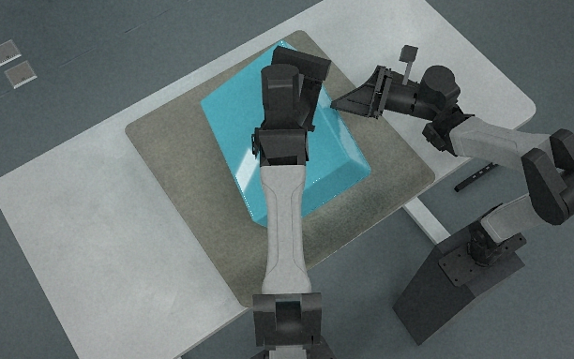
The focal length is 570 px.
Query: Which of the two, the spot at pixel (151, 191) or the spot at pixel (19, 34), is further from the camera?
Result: It's the spot at pixel (19, 34).
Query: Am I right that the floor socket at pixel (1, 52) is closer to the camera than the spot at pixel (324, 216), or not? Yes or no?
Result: No
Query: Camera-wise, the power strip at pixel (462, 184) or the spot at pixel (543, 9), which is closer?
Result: The power strip at pixel (462, 184), I think.
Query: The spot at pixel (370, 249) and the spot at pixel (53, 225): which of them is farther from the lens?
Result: That would be the spot at pixel (370, 249).
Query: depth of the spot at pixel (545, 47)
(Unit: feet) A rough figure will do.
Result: It's roughly 7 ft from the lens.
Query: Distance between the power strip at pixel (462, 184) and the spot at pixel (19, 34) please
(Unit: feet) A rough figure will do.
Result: About 6 ft.
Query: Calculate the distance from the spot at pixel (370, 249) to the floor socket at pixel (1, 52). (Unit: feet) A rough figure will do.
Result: Estimated: 5 ft.
